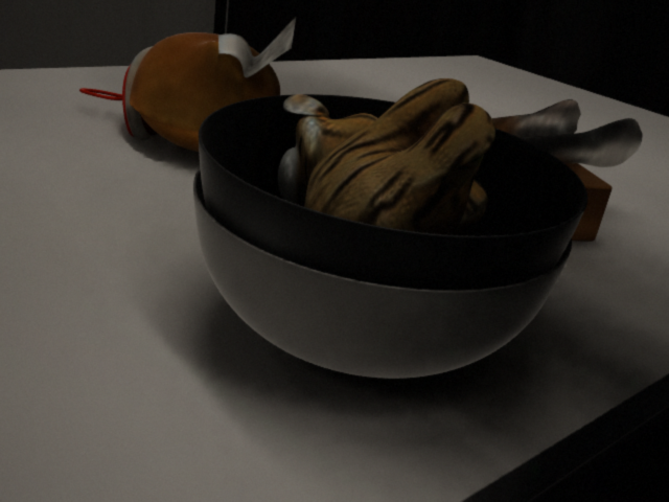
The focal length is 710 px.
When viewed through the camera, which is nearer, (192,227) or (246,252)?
(246,252)

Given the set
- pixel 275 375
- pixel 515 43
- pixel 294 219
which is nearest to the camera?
pixel 294 219

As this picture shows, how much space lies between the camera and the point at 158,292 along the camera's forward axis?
0.359 m

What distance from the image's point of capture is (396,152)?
0.299 m

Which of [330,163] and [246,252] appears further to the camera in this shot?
[330,163]

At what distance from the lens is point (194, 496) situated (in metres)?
0.245

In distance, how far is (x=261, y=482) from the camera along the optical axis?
0.254 m

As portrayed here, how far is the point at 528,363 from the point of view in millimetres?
349

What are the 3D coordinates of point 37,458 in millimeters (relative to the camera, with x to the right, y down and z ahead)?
(-104, 73, 250)

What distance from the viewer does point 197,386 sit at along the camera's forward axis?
0.297m

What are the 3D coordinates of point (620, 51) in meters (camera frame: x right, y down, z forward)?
(0.454, -0.316, 1.133)

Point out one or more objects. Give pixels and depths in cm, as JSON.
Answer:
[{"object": "grey bowl", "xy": [411, 324], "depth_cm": 26.3}]

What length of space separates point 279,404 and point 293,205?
0.091 m

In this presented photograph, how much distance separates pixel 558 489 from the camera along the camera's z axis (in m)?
0.199

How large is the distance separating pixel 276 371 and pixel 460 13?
1.188 m

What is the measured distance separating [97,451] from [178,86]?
0.301 m

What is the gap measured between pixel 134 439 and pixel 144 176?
0.862 ft

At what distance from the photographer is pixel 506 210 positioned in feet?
1.217
